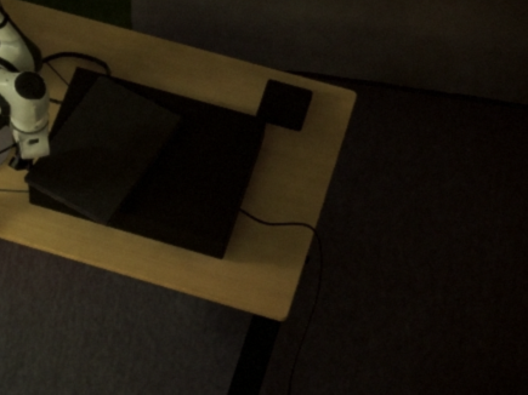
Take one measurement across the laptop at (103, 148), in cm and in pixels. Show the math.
Physical size ≈ 23.2 cm
Endpoints: (65, 122), (142, 176)
Apparent size = √((142 − 65)² + (176 − 122)²) = 94 px
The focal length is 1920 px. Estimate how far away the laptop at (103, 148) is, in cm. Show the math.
Distance from the camera = focal length × physical size / apparent size = 1920 × 23.2 / 94 = 473.9 cm
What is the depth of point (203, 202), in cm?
446.7
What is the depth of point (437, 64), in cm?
534.1
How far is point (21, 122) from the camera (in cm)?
427.3
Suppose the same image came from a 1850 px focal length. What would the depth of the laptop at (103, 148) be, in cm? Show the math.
Distance from the camera = focal length × physical size / apparent size = 1850 × 23.2 / 94 = 456.6 cm
